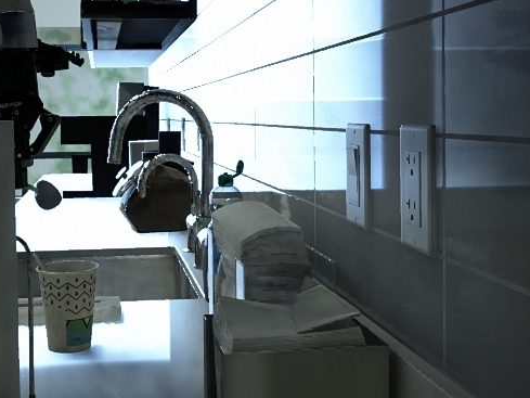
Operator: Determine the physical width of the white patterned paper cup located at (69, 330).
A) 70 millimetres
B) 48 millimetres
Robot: A) 70 millimetres
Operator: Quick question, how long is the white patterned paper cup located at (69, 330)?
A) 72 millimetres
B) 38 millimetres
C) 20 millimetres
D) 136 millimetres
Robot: D) 136 millimetres
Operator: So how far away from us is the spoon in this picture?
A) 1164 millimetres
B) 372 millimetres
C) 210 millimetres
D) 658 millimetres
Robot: A) 1164 millimetres
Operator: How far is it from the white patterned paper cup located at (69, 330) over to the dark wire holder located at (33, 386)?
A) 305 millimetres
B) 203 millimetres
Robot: A) 305 millimetres
